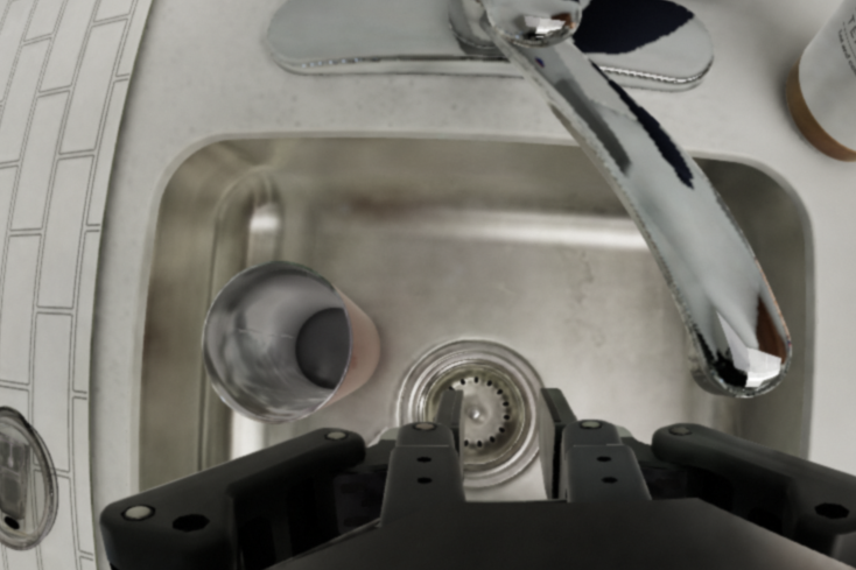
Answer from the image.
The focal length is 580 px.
The in-plane displacement between the gripper axis and the white mat at (7, 324) amounts to 31.2cm left and 0.9cm up.
The left-right offset of point (662, 368) with respect to the end effector is 13.4cm right.
To point right at point (60, 259), I need to shift 26.4cm left and 4.8cm up.
The reddish tumbler at (309, 357) lies roughly 29.8cm from the fingertips.
Along where the gripper points, the separation between its tips and the white mat at (7, 324) is 12.3cm.
